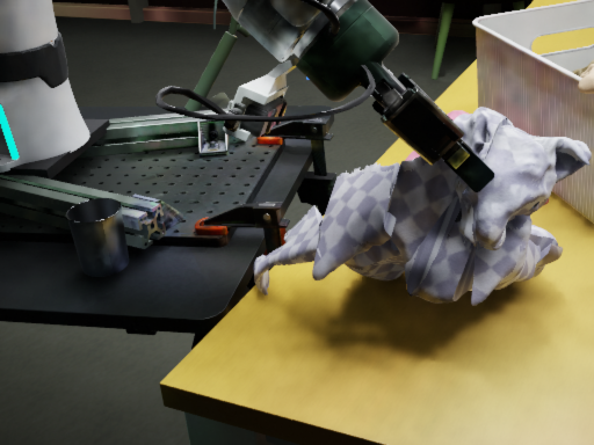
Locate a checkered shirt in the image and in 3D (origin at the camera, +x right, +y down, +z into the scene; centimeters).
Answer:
(419, 199), at (10.5, -1.9, 75.7)

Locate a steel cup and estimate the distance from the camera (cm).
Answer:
(104,259), 94.7 cm

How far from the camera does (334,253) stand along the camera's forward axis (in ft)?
2.559

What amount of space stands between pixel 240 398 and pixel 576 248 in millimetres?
406

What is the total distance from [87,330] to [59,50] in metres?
1.223

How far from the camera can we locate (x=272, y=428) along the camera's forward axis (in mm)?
745

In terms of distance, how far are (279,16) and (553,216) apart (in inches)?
19.14

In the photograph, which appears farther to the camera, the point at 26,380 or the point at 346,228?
the point at 26,380

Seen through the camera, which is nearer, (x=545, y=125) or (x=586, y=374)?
(x=586, y=374)

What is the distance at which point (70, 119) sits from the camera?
3.727 ft

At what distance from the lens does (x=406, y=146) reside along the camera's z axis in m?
1.216

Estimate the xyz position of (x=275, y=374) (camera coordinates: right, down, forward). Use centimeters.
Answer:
(-1.9, 13.6, 78.4)

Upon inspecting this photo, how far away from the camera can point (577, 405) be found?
0.714 metres

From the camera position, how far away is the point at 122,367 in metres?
2.053

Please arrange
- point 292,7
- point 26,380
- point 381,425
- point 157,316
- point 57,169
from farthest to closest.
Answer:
point 26,380 → point 57,169 → point 157,316 → point 381,425 → point 292,7

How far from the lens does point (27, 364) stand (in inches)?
82.62

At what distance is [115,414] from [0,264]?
971 mm

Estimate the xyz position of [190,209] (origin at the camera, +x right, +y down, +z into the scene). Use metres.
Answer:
(-0.128, -0.016, 1.061)

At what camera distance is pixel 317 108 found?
1370mm
